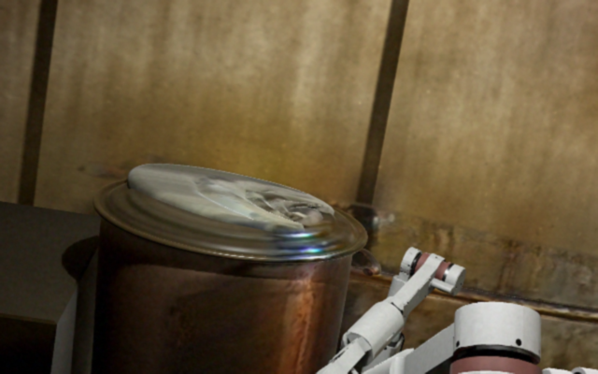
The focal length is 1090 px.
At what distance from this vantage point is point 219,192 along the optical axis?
5.449 feet

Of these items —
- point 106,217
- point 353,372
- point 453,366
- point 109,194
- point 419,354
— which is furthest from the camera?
point 109,194

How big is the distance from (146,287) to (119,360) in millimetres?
126

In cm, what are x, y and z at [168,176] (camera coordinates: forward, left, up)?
(170.3, 20.4, 1.7)

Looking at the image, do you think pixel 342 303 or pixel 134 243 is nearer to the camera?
pixel 134 243

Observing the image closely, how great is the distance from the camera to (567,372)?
3.403 feet

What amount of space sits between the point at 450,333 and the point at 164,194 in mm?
626

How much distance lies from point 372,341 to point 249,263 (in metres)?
0.197

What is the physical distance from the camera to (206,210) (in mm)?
1556

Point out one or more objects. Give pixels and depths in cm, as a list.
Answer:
- grey marbled disc [220, 200]: 162.4 cm
- pot lid [287, 247]: 150.5 cm

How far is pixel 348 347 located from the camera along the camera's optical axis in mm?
1448

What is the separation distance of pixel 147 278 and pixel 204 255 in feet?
0.317

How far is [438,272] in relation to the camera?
1.654 metres

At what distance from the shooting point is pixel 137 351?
1528 mm

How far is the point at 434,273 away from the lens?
5.397 feet

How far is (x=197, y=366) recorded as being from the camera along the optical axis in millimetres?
1502

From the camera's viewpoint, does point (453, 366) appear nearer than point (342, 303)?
Yes

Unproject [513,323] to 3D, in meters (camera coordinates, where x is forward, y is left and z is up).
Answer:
(1.031, -0.203, -0.129)
